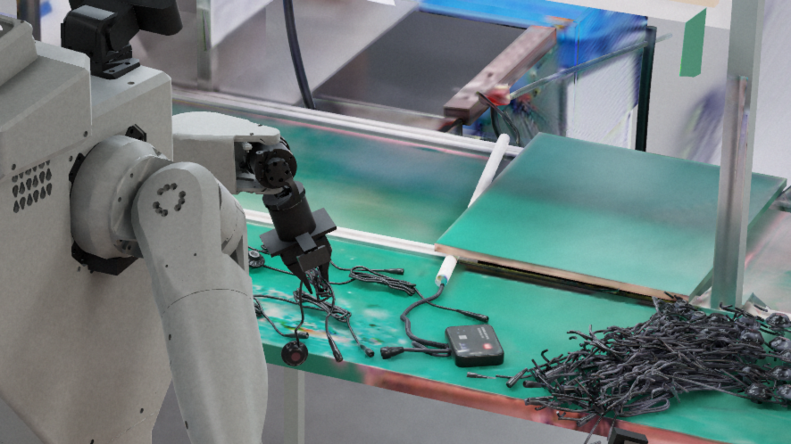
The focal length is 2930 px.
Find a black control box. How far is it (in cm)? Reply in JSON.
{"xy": [462, 344], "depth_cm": 442.5}
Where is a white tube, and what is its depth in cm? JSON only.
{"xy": [482, 185], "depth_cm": 494.7}
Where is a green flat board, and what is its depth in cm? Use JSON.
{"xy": [627, 195], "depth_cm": 489.5}
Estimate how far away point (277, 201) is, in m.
4.133
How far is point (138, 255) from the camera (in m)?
3.665
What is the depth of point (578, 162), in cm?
501.9
